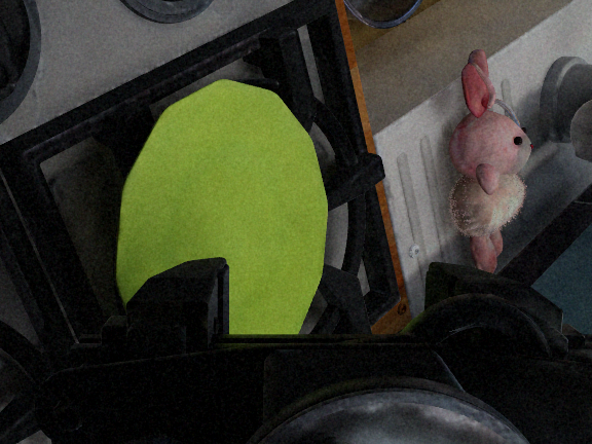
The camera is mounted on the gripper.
the pink plush bunny @ [488, 176] → the spot at [208, 358] length:
26.1 centimetres.
sensor-to-spot at [103, 262] distance:
25.2 centimetres.
measured depth of the pink plush bunny @ [488, 176]:
36.7 centimetres.
distance between the spot at [269, 125] and the spot at [251, 218]:
3.1 centimetres.
viewer distance to the spot at [48, 127]:
22.7 centimetres.
the spot at [237, 382]-the spot at [269, 125] closer to camera:
The spot at [237, 382].
the spot at [208, 358] z distance from camera:
13.0 centimetres.
